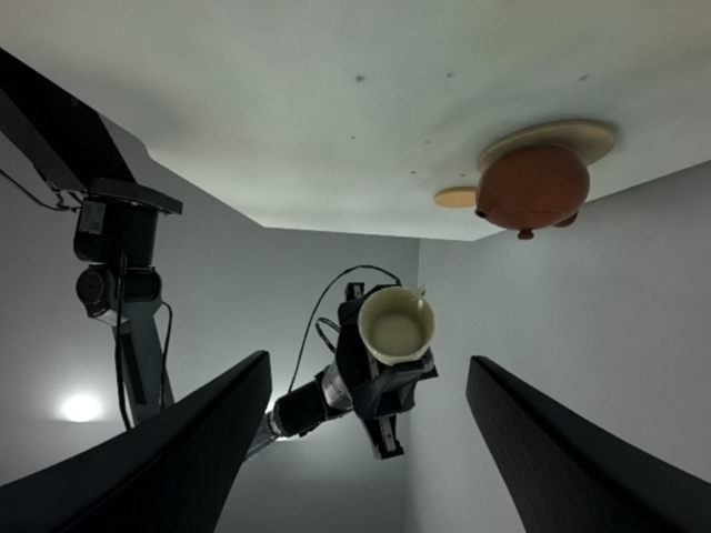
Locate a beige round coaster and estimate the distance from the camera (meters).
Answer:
(596,139), 0.206 meters

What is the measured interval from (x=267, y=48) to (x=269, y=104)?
53 mm

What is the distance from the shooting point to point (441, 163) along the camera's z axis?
11.00 inches

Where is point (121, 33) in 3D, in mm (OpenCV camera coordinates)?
(-137, -136, 149)

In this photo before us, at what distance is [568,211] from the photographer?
0.212 m

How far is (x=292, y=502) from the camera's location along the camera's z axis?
48.18 inches

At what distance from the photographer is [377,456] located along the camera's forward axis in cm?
20.7

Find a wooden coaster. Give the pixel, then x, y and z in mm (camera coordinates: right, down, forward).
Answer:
[466,194], at (151, -98, 348)

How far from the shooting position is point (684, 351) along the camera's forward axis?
25.1 cm

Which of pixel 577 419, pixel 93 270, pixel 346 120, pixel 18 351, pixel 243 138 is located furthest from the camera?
pixel 18 351

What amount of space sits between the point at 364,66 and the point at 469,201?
10.60 inches

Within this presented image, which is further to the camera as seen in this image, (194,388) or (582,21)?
(194,388)

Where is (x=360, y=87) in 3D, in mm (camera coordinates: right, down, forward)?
(3, -125, 177)

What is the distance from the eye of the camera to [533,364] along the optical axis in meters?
0.455

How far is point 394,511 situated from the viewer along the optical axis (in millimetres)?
1261

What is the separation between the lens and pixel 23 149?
400 mm

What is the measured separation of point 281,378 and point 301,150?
122.6 cm

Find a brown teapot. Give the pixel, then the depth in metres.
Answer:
(527, 168), 0.205 metres

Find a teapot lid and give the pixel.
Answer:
(520, 221)

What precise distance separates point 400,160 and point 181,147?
0.796 ft

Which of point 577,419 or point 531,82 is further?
point 531,82
